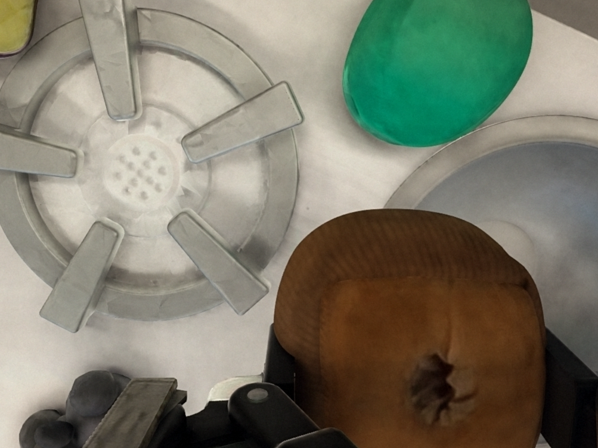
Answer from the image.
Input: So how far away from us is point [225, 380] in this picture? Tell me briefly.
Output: Close to 133 millimetres.
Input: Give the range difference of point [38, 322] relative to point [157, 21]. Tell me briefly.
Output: About 38 millimetres further away.
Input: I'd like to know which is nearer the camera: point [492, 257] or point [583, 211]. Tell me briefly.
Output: Point [492, 257].
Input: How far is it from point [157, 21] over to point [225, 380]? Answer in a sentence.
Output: They're about 155 millimetres apart.
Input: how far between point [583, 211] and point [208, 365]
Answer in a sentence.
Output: I get 206 millimetres.
